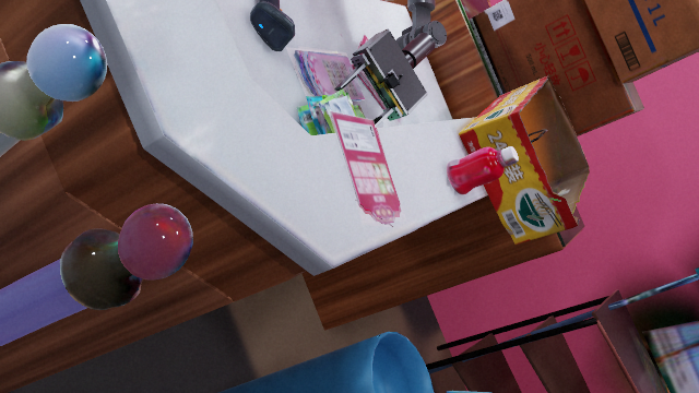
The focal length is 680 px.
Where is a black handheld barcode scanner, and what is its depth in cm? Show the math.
Position in the image: (283, 27)
Edge pixels: (257, 34), (285, 14)
Span in pixels = √((285 − 257)² + (34 − 14)²) = 34 px
Actual span ≈ 6.7 cm
Depth = focal length × actual span / span in pixels = 680 × 6.7 / 34 = 134.0 cm
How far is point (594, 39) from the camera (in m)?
1.85
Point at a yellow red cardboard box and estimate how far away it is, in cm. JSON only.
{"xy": [548, 141], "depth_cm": 192.5}
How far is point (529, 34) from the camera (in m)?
1.93
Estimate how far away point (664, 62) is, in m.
1.74
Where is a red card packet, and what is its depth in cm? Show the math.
Position in the image: (360, 169)
Edge pixels: (349, 114), (384, 221)
Span in pixels = √((384 − 349)² + (221 − 114)²) = 113 px
Actual span ≈ 19.4 cm
Depth = focal length × actual span / span in pixels = 680 × 19.4 / 113 = 116.7 cm
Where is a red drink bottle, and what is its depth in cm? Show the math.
Position in the image: (465, 176)
Edge pixels: (449, 181), (503, 159)
Span in pixels = √((503 − 449)² + (181 − 159)²) = 58 px
Actual span ≈ 11.7 cm
Depth = focal length × actual span / span in pixels = 680 × 11.7 / 58 = 137.2 cm
